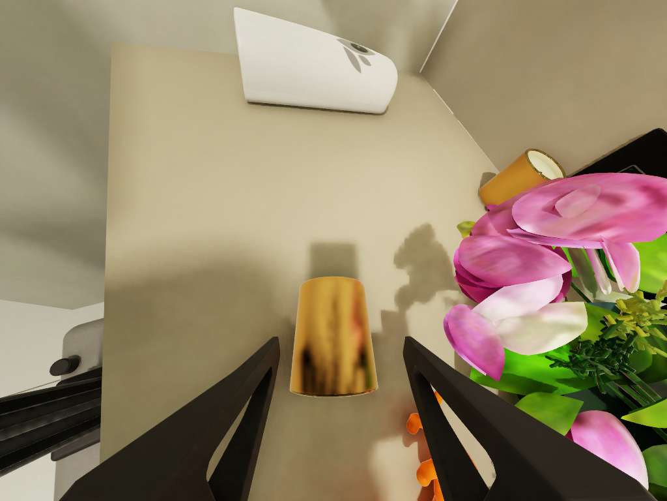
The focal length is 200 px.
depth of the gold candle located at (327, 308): 11.5 cm
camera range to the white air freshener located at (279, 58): 20.9 cm
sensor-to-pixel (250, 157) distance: 20.6 cm
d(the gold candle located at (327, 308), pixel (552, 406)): 13.4 cm
